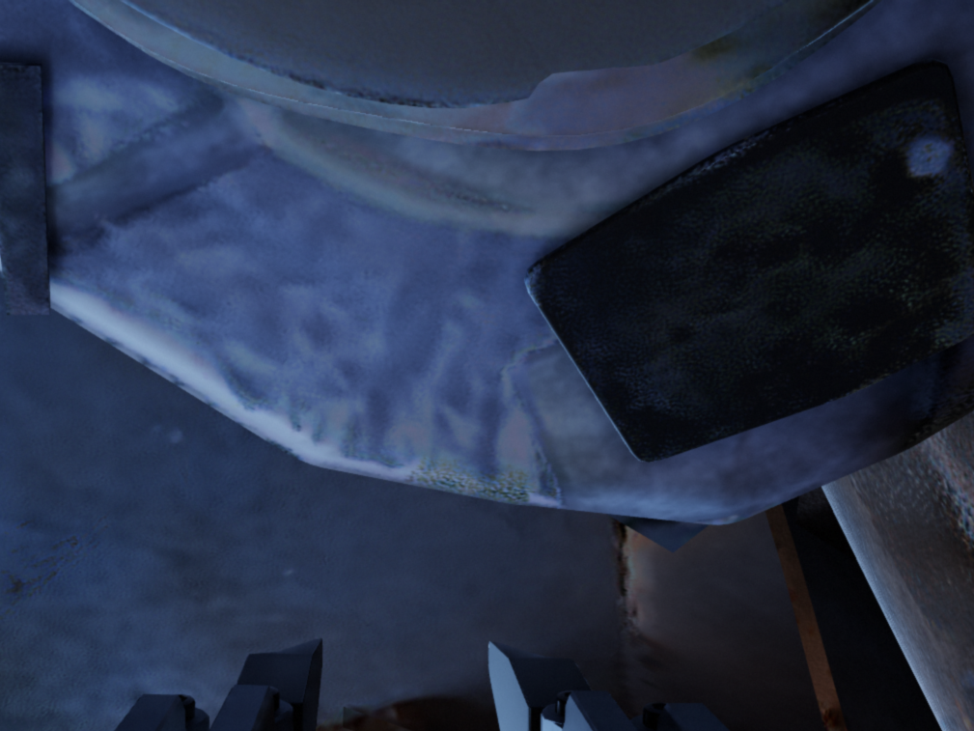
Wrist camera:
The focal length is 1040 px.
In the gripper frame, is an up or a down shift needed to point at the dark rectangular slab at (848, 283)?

Move the gripper up.

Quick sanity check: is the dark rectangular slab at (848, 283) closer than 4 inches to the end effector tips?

no

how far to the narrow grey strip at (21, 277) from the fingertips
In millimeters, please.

It's 227 millimeters.

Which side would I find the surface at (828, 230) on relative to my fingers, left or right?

I'm going with right.

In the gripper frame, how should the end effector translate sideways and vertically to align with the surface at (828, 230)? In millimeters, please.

It's 151 millimeters right and 107 millimeters up.

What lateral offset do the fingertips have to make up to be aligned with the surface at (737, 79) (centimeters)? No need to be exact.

Something like 10 centimeters right.

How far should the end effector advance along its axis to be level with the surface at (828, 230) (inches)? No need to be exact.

Still 6 inches.

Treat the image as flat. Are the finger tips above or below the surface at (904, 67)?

The finger tips appear below the surface at (904, 67) in the image.

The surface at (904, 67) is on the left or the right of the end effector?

Going by the photo, right.

